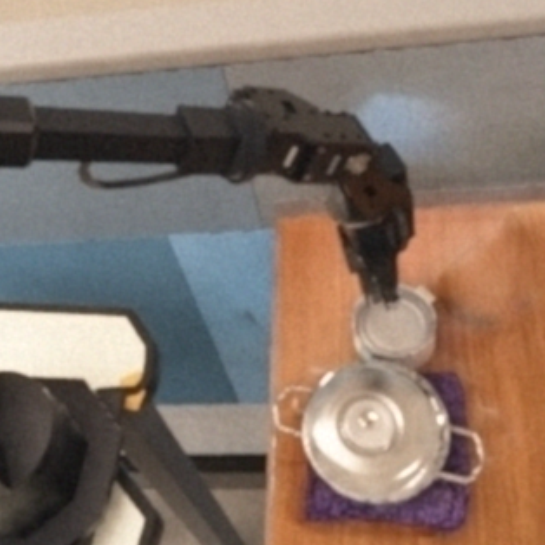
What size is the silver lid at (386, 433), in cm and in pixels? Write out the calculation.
Actual span ≈ 9.5 cm
Endpoints: (304, 433), (439, 433)
Span in pixels = 439 - 304 = 135 px
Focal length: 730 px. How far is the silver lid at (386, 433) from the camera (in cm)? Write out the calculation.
Distance = focal length × actual span / span in pixels = 730 × 9.5 / 135 = 51.4 cm
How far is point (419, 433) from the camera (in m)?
0.511
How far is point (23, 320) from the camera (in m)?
0.698
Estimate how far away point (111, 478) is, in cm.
56.3
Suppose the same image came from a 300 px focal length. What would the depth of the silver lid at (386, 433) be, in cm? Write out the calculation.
Distance = focal length × actual span / span in pixels = 300 × 9.5 / 135 = 21.1 cm
